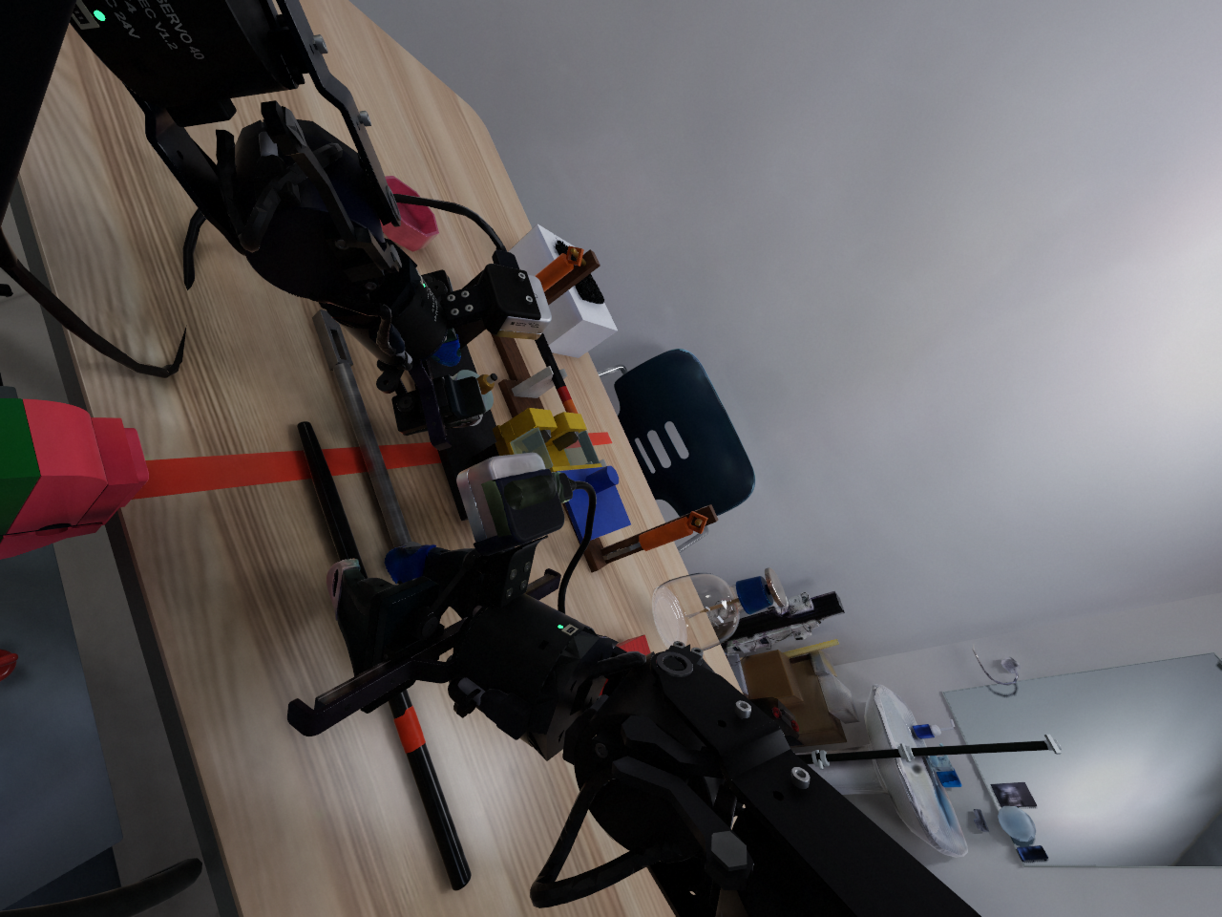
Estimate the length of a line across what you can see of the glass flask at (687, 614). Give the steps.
Real span ~ 11.3 cm
Endpoints: (653, 626), (738, 597)
Apparent span = sqrt((738 - 653)**2 + (626 - 597)**2) = 90 px
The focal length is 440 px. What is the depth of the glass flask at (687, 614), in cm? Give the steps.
Distance from the camera = focal length * real span / apparent span = 440 * 11.3 / 90 = 55.2 cm
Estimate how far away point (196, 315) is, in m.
0.271
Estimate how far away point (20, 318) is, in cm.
72.1
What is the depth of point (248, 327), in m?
0.295
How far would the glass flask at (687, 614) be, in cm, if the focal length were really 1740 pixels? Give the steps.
Distance from the camera = focal length * real span / apparent span = 1740 * 11.3 / 90 = 218.5 cm
